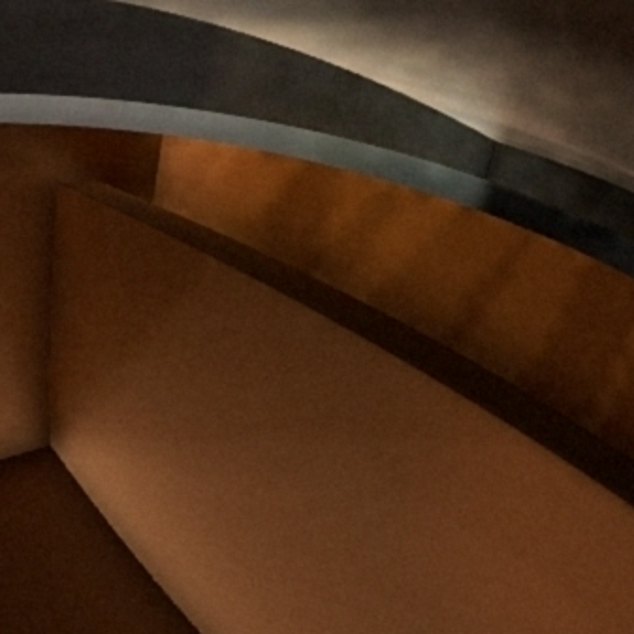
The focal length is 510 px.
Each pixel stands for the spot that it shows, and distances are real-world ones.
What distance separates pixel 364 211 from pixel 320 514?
0.052 meters

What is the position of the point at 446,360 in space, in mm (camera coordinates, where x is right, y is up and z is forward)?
(17, -5, 64)

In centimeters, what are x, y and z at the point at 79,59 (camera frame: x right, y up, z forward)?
(-7.2, 8.7, 14.0)

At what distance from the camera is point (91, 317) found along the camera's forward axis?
0.357 ft

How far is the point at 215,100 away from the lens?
189 mm

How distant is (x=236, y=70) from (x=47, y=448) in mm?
160

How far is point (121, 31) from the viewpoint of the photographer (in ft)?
0.481

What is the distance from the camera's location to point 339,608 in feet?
0.232

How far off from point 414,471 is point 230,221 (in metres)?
0.073

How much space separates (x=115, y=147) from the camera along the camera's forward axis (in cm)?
12.1

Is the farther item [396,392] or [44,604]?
[44,604]

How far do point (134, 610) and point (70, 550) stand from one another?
2.4 cm

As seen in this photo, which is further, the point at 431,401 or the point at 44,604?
the point at 44,604

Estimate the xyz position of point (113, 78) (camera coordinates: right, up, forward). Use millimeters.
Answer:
(-65, 84, 152)

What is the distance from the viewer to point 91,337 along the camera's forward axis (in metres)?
0.110

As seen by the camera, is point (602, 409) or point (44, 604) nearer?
point (602, 409)

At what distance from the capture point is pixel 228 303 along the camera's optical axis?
0.257ft

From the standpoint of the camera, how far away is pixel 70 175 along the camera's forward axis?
114mm

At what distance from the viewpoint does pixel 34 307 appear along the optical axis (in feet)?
0.393

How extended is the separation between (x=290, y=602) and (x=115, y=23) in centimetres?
17.4
